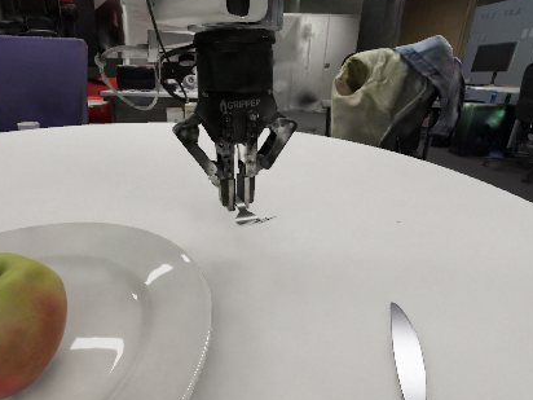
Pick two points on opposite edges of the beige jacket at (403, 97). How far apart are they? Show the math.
Actual size ~ 64.8 cm
Edge pixels: (331, 113), (465, 84)
Apparent size = sqrt((465 - 331)**2 + (113 - 84)**2) = 137 px
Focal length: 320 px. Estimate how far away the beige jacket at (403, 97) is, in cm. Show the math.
Distance from the camera = focal length * actual size / apparent size = 320 * 64.8 / 137 = 151.4 cm
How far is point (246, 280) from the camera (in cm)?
28.1
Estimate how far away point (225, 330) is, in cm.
22.7
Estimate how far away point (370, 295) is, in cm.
26.4
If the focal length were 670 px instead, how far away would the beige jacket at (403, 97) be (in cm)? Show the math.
Distance from the camera = focal length * actual size / apparent size = 670 * 64.8 / 137 = 316.9 cm
